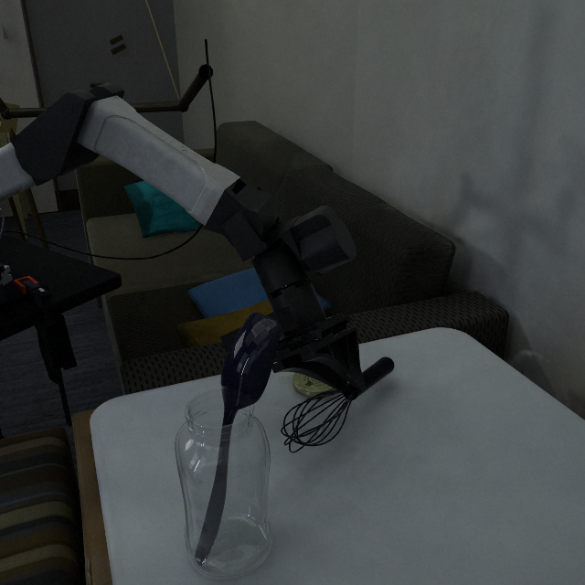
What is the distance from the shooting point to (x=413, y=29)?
1.318 metres

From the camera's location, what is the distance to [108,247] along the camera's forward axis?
196.6 centimetres

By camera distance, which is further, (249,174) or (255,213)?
(249,174)

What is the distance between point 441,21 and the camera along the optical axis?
4.018 ft

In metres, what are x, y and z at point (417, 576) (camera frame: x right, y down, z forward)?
(0.118, 0.268, 0.558)

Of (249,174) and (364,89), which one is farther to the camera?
(249,174)

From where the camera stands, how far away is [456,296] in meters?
1.206

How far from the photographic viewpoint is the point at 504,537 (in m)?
0.598

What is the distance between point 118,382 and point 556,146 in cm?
158.4

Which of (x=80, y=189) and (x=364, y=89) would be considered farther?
(x=80, y=189)

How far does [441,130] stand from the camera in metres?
1.284

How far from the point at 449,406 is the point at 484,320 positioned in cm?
38.6

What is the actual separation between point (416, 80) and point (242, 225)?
33.28 inches

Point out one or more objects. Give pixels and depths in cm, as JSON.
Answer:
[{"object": "dark blue spoon", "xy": [249, 380], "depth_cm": 50.6}, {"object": "clear jar", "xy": [218, 528], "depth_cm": 52.1}, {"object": "whisk", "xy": [388, 365], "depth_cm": 82.1}]

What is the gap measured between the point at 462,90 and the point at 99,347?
5.373 ft

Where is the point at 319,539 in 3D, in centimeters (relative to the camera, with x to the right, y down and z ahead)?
(2.7, 25.0, 59.6)

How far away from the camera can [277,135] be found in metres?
2.085

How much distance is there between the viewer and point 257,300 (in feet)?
4.677
